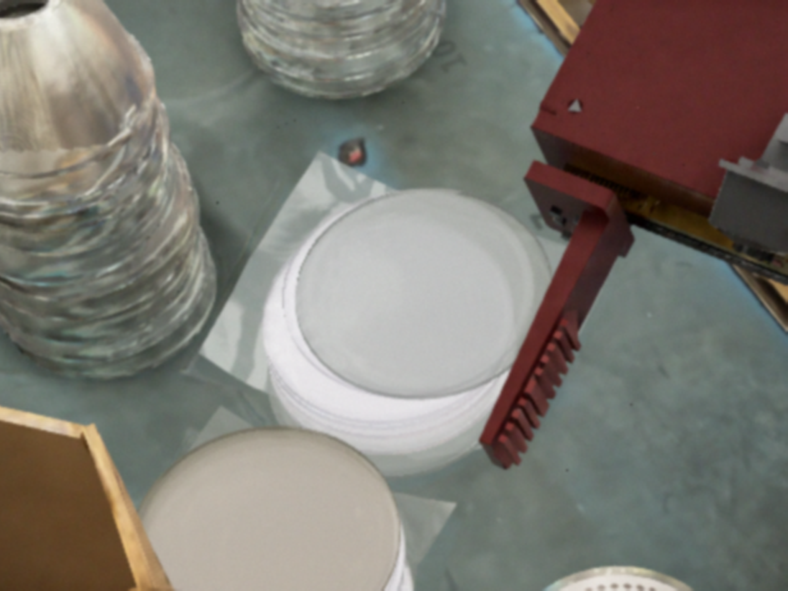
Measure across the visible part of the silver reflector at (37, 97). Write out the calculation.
Actual span ≈ 5.5 cm
Edge pixels: (37, 11), (37, 178)
Span in pixels = 178 − 11 = 167 px
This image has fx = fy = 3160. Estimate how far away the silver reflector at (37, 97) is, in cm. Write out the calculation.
Depth = focal length × actual span / span in pixels = 3160 × 5.5 / 167 = 104.1 cm
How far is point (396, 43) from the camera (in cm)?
112.8
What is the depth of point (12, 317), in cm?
108.0
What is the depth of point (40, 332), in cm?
107.5
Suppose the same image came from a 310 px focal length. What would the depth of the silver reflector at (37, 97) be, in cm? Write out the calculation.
Depth = focal length × actual span / span in pixels = 310 × 5.5 / 167 = 10.2 cm
